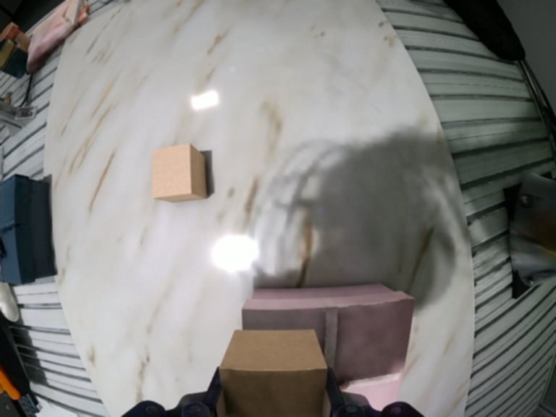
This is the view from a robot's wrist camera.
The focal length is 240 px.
**I'd like to know the vertical offset, gripper frame, from my fingers' line to the tan box at (170, 177). (in m) A rough figure will do.**
up 0.13 m

**For the fingertips to meet the dark blue gift box at (40, 246), what sideways, vertical and forward/back shift is required, in m? A rough figure will do.**
left 0.34 m / up 0.05 m / forward 0.10 m

**Give me the range from the camera to the tan box at (170, 177). (in m) A rough figure will do.**
approximately 0.21 m

